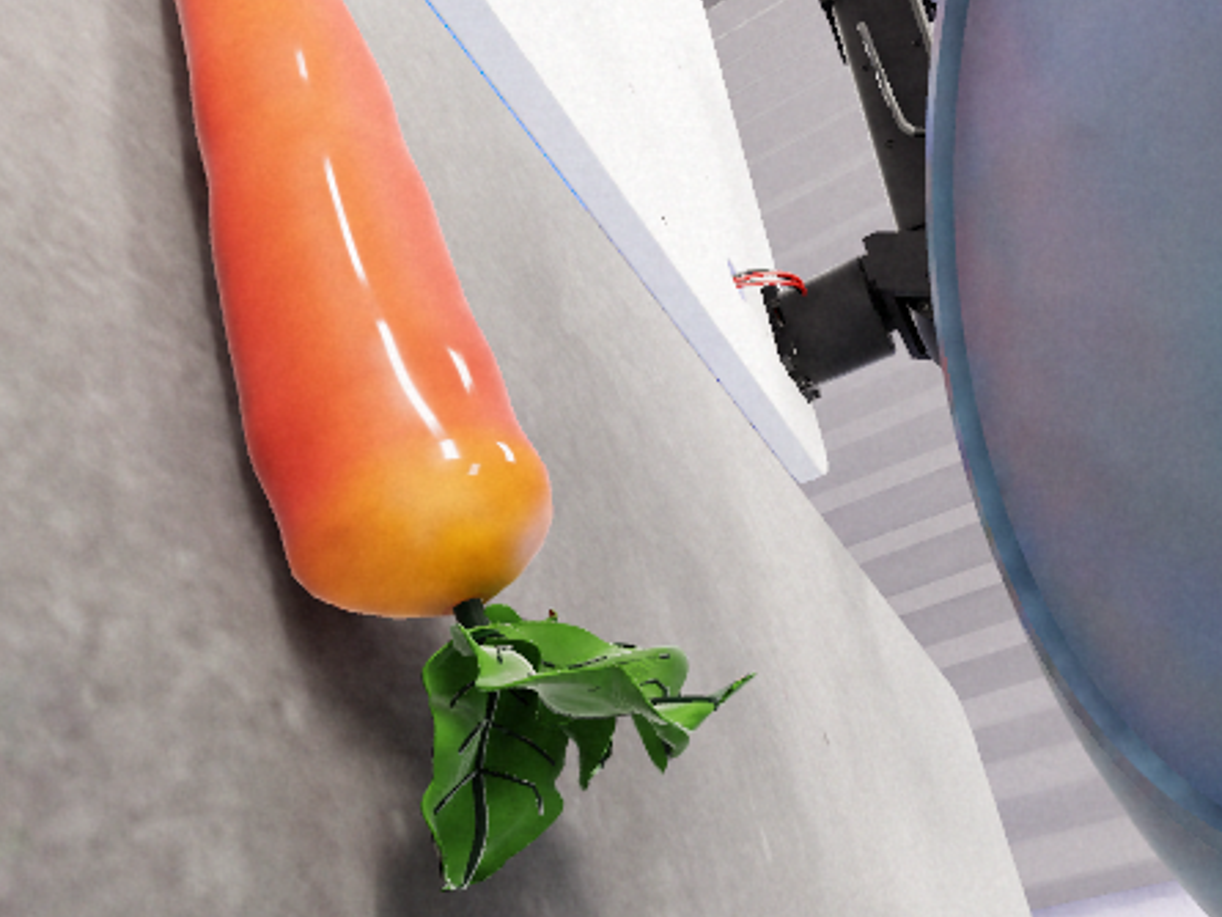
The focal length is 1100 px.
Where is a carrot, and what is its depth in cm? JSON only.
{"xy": [319, 358], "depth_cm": 14.0}
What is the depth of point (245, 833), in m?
0.132
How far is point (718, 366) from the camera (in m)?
0.535
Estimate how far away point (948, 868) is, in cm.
55.2
